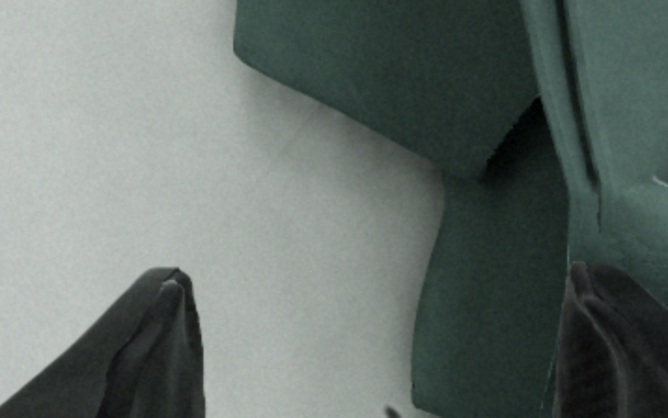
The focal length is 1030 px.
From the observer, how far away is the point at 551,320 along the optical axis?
0.746ft

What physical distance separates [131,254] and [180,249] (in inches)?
0.61

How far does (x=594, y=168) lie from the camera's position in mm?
114

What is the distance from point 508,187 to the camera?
227 mm

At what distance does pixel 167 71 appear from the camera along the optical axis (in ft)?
0.874

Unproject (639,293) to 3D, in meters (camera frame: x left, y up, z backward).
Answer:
(-0.030, -0.008, -0.103)

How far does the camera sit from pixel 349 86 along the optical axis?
22.5 cm

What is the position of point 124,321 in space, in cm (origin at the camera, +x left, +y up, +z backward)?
(2.0, -1.1, -10.0)

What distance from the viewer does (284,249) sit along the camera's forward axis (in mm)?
261

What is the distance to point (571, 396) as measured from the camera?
0.111 metres

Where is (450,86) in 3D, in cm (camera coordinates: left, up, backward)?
(-2.5, 2.6, -22.0)

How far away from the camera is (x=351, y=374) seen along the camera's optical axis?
0.259 metres

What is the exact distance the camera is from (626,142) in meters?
0.116
